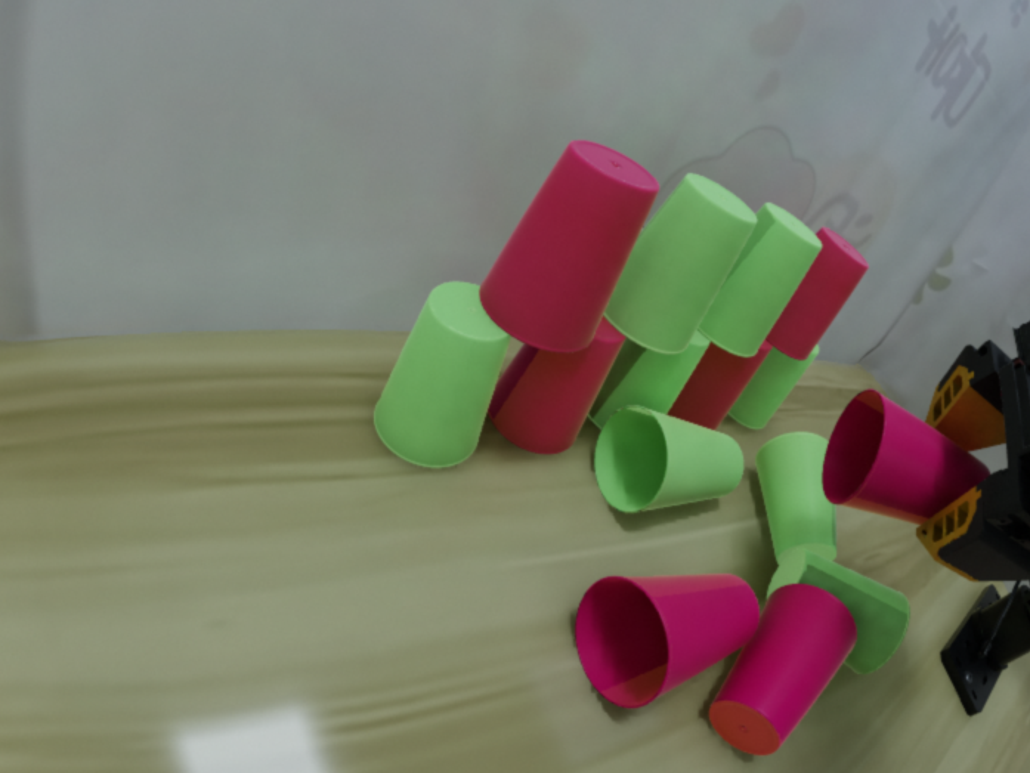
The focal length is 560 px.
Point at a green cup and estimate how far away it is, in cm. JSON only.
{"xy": [649, 464], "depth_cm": 35.5}
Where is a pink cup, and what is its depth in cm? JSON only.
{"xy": [890, 439], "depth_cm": 21.8}
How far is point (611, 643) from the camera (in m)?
0.27
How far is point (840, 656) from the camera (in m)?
0.26
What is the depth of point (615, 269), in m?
0.23
